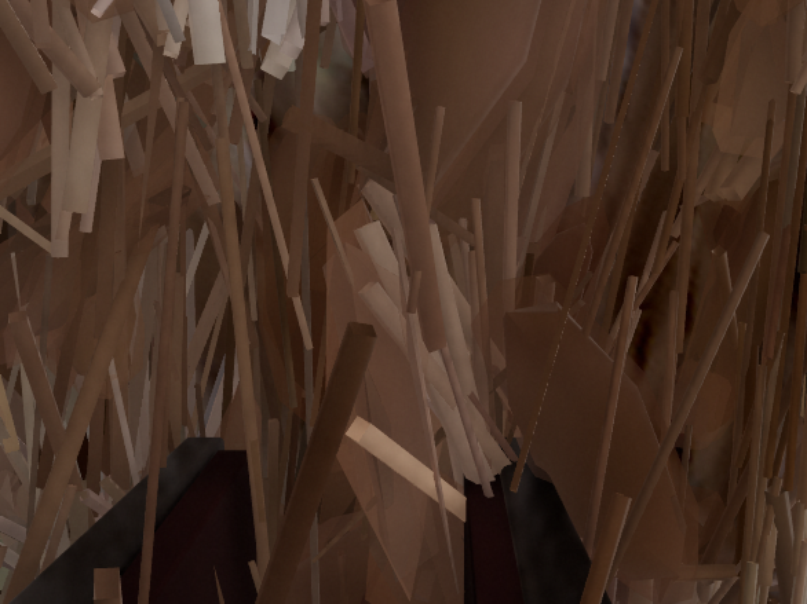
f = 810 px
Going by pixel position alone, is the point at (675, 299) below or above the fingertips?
above

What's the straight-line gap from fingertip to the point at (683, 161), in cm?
~5.2 cm

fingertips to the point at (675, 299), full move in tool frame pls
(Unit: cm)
right: 3.5 cm, up: 2.2 cm, forward: 2.1 cm

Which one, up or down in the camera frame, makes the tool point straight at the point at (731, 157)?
up

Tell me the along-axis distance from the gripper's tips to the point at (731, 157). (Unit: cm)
~2.2 cm

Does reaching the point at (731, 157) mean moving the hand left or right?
right

